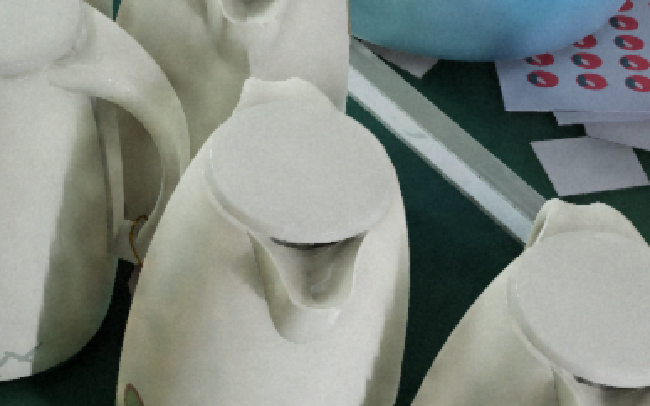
- the white pitcher at x=247, y=401 depth from viewpoint: 32 inches
- camera proximity pixel x=146, y=343 vs pixel x=419, y=249: Pixel x=146, y=343
- depth of pixel x=10, y=378: 37 inches
- measured depth of pixel x=491, y=42: 46 inches
- 3D distance between pixel x=419, y=249 and the white pitcher at x=247, y=401: 11 inches
